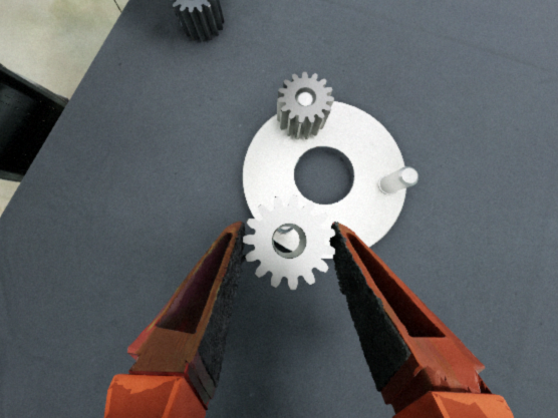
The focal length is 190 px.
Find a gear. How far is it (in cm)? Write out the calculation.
Position in the image: (311, 123)
Opposite edges: (276, 106), (330, 106)
Span in the image = 330 - 276 = 54 px
True span ≈ 4.0 cm
Depth = focal length * true span / span in the image = 190 * 4.0 / 54 = 14.1 cm
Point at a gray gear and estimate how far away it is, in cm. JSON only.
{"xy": [205, 4], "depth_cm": 16.3}
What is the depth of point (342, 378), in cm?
14.5
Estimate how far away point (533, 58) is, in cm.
18.1
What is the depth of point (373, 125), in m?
0.165
